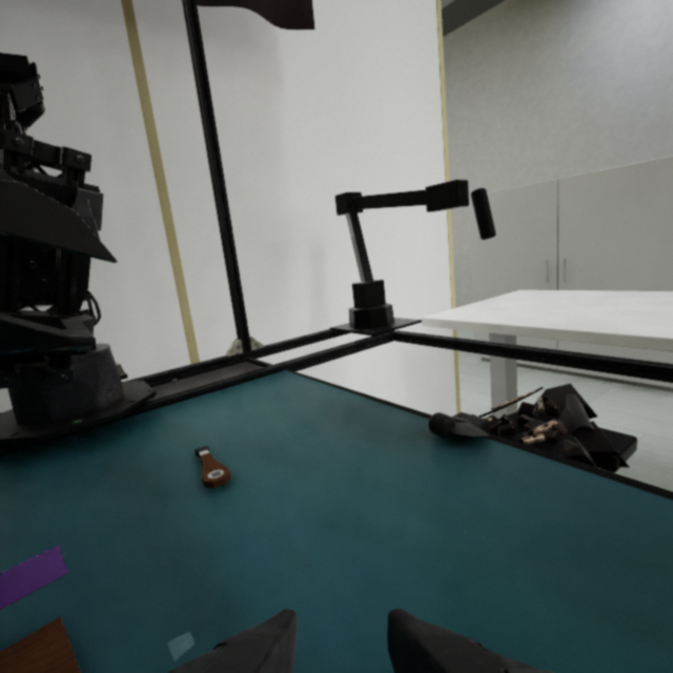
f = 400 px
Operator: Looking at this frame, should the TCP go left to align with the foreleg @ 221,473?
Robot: yes
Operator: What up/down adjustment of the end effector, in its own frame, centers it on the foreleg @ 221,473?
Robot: down: 0.059 meters
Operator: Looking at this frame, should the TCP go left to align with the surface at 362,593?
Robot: no
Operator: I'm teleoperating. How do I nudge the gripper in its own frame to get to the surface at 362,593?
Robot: right: 0.014 meters, down: 0.083 meters, forward: 0.137 meters
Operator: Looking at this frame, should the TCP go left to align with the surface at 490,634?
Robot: no
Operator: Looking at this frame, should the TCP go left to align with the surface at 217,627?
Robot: yes
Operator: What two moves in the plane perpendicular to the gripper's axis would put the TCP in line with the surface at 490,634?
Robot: right: 0.079 meters, down: 0.083 meters
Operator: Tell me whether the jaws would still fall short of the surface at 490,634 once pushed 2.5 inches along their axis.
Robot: yes
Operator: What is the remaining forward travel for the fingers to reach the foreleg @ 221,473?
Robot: 0.280 meters
